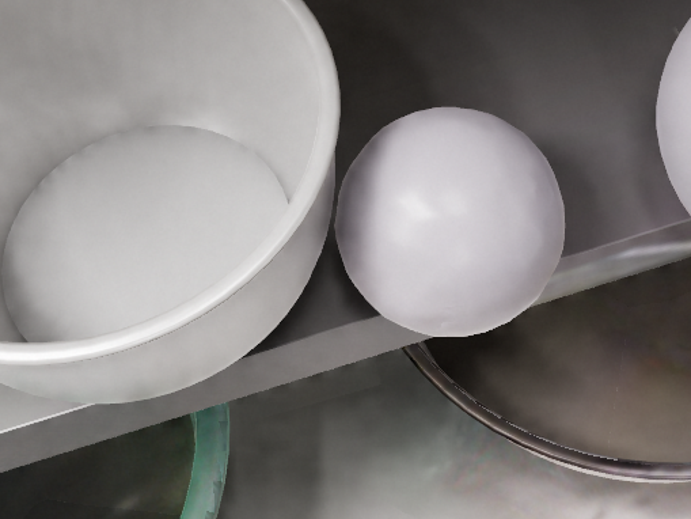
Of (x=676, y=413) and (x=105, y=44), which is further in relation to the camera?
(x=676, y=413)

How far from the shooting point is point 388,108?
599 mm

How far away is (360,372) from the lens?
879 mm

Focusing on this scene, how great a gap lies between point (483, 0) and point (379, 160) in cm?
18.1

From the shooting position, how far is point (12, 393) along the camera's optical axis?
54.8cm

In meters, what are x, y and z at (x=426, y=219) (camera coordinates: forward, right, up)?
(0.466, 0.032, 0.016)

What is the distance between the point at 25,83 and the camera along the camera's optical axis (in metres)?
0.575

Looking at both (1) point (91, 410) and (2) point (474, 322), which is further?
(1) point (91, 410)

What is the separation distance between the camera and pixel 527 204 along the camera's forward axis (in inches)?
18.63

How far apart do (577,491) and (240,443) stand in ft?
0.793

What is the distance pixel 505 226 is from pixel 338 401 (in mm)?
424

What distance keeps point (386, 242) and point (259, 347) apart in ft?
0.325

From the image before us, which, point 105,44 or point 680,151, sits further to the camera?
point 105,44

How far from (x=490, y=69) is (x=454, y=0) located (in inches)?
2.02

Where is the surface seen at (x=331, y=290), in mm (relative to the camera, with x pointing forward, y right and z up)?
(552, -6, -14)

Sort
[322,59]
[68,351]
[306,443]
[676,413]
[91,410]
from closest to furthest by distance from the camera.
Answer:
[68,351]
[322,59]
[91,410]
[676,413]
[306,443]

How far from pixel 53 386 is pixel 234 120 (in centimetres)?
17.8

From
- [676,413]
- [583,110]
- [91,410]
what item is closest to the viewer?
[91,410]

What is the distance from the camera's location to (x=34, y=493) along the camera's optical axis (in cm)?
77.5

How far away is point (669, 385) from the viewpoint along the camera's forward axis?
2.509 ft

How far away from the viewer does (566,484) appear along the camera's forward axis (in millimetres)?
818

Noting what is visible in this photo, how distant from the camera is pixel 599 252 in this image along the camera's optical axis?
1.797 feet

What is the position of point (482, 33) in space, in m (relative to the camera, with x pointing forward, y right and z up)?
(0.615, 0.072, 0.118)
